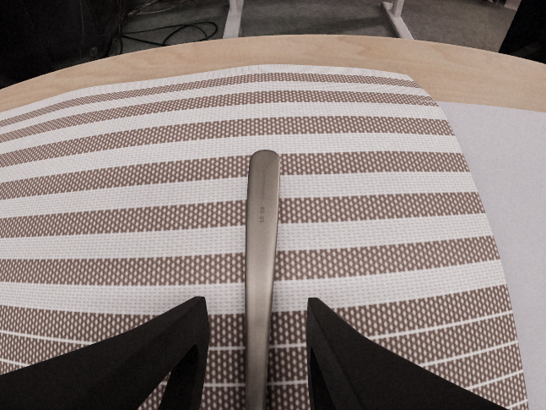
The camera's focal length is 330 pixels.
Lining the jaws up with the silver fork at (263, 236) requires a translation of 0.001 m to the right and 0.010 m up.
Lining the jaws up with point (229, 248) requires a translation of 0.012 m to the left and 0.006 m up.
Lining the jaws up with point (359, 152) requires a translation of 0.042 m to the right and 0.036 m up.
Lining the jaws up with point (82, 126) requires a translation of 0.103 m to the left and 0.052 m up.
Projected onto the approach axis, the distance from the fingertips to the silver fork comes to 0.033 m.
